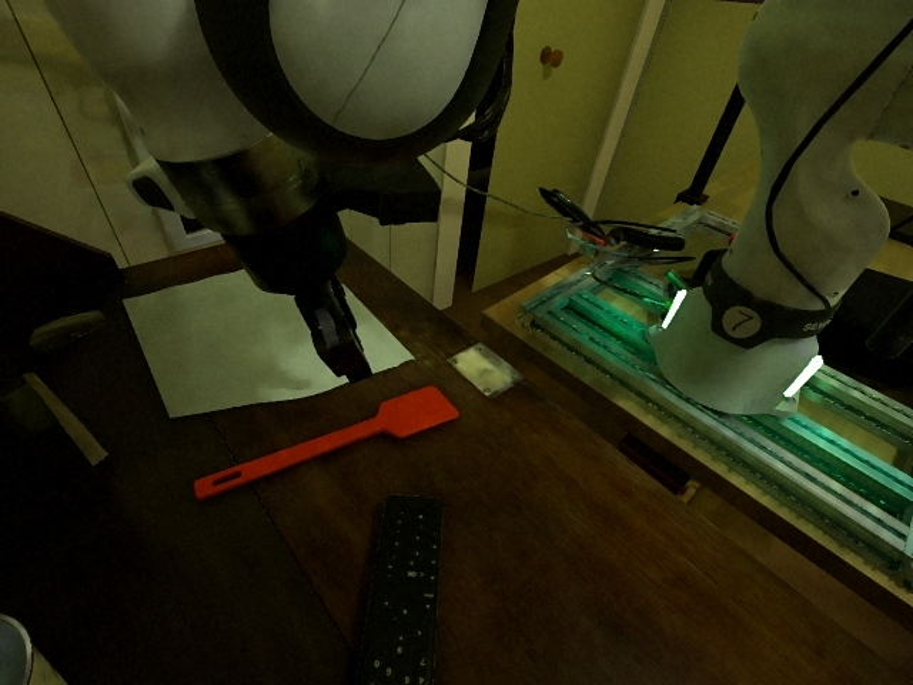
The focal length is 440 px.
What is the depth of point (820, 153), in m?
0.362
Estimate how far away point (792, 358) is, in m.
0.463
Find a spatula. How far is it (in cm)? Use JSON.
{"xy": [395, 418], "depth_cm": 48.8}
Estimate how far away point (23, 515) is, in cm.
34.9
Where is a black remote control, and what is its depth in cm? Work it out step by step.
Position in the image: (407, 624)
Edge pixels: (371, 588), (437, 593)
Size in the image = sqrt((437 - 371)^2 + (593 - 588)^2) = 66 px
Actual size ≈ 5.2 cm
Depth = focal length * actual size / size in the image = 440 * 5.2 / 66 = 34.7 cm
